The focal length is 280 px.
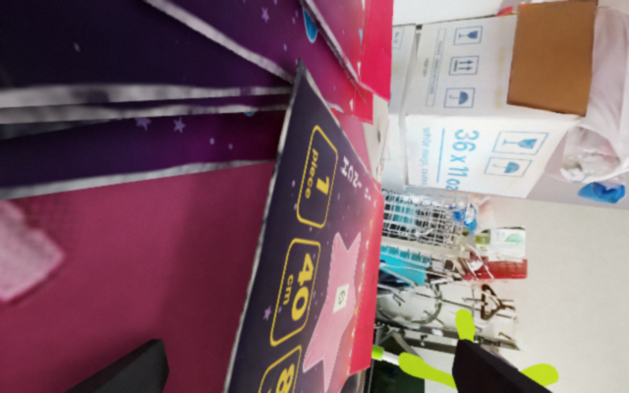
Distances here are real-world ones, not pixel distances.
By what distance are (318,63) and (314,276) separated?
0.098 meters

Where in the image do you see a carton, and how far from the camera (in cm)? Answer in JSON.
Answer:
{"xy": [539, 89], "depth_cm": 51.4}

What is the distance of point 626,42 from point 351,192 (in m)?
0.671

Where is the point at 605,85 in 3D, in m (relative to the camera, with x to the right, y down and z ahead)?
(0.519, -0.197, 0.490)

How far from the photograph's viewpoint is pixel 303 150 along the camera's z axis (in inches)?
4.03

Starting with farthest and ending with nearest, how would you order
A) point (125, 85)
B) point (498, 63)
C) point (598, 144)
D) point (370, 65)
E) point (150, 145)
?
point (498, 63) > point (598, 144) > point (370, 65) > point (150, 145) > point (125, 85)

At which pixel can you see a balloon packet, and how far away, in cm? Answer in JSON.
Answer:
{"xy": [285, 337], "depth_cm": 10.8}

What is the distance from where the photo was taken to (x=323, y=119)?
0.117 m

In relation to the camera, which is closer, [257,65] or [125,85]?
[125,85]

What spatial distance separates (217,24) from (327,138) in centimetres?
6.6

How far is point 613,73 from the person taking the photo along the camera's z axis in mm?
488

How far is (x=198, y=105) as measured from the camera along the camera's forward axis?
0.238ft

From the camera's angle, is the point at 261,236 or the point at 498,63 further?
the point at 498,63

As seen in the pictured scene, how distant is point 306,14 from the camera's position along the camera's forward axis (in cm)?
10.8

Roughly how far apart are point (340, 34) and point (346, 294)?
16.0cm

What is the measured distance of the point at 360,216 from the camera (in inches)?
8.10

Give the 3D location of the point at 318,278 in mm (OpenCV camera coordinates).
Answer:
(2, 41, 137)

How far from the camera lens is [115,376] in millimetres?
63

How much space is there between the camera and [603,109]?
484mm
